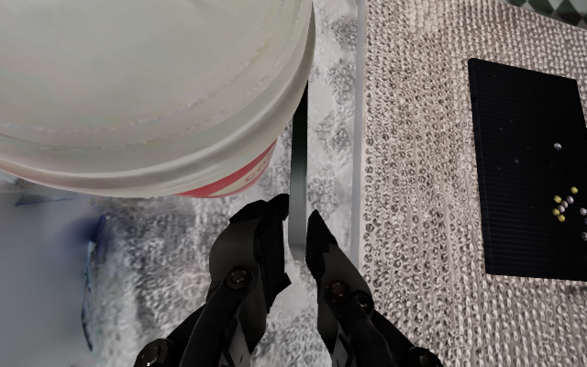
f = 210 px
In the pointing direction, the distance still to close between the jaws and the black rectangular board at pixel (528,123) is 9.2 cm.
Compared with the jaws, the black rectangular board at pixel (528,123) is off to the right.
